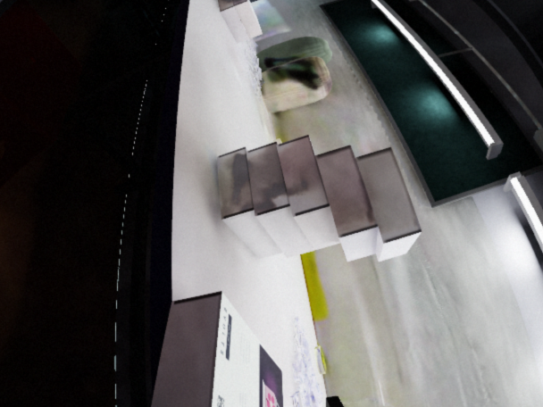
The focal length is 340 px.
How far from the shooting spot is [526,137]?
1.020 m

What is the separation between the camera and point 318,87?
4.170ft

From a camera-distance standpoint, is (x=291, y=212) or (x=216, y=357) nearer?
(x=216, y=357)

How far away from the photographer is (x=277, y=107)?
1.337m

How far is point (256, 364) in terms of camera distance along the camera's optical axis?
29.0cm

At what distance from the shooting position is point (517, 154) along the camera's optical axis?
1005 mm

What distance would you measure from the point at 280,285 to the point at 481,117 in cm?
98.1

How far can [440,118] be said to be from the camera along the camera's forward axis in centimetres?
119.1

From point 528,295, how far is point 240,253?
35.03 inches

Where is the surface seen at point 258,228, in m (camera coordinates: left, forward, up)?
(0.019, 0.503, -0.037)

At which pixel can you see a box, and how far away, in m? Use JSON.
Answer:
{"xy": [346, 175], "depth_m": 0.422}

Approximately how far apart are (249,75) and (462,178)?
32.80 inches

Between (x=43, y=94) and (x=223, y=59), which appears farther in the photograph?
(x=223, y=59)

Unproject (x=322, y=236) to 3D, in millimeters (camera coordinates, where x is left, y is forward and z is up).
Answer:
(-80, 522, -52)

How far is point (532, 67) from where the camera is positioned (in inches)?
0.46

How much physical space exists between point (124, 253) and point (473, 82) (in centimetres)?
169.5

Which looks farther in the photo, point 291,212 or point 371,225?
point 291,212

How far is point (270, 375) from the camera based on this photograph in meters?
0.315

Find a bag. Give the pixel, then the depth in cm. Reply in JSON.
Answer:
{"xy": [297, 77], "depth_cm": 130.9}
